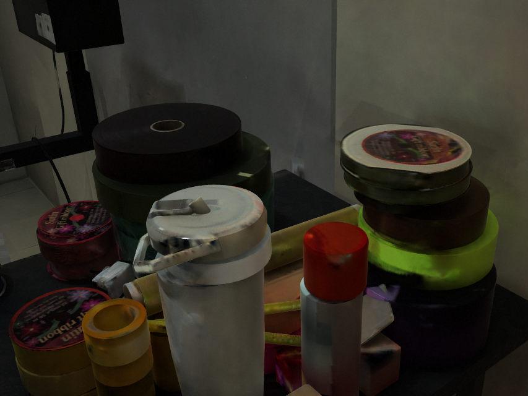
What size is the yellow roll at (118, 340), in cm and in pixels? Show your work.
Physical size ~ 6.1 cm
Endpoints: (110, 299), (123, 364)
Apparent size = sqrt((123 - 110)**2 + (364 - 299)**2) = 66 px
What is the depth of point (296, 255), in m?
0.68
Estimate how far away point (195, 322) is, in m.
0.48
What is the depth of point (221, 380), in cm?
50.9
